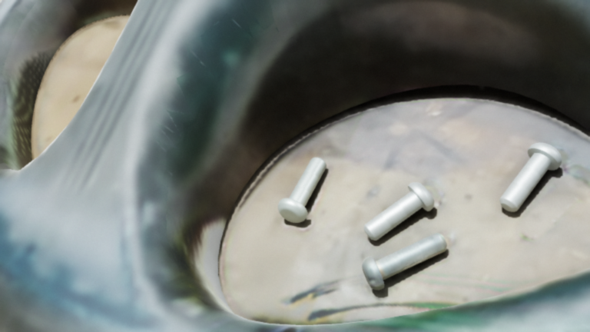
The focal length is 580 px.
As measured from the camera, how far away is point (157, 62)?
175 millimetres

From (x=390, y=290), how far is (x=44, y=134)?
18.3 centimetres

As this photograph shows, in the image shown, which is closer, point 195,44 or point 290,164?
point 195,44

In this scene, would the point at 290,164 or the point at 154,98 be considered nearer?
the point at 154,98

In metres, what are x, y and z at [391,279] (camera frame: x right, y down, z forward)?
(0.028, 0.032, 0.167)

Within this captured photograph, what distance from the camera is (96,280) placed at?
0.16 metres

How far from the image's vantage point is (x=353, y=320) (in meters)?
0.16

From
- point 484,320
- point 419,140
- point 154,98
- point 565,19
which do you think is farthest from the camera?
point 419,140

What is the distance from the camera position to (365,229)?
0.568 feet

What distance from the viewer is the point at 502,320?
123mm

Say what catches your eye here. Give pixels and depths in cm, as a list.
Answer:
- bolt [314,173]: 19.3 cm

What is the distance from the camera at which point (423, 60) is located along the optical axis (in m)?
0.19

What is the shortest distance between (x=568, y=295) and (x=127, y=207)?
0.11m

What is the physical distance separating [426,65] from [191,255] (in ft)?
0.32

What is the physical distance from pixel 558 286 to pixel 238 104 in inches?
4.25

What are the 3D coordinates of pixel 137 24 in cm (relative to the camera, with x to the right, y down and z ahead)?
(-5.0, -4.4, 18.4)

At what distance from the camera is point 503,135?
0.18m

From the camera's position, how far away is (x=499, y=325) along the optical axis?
0.403ft
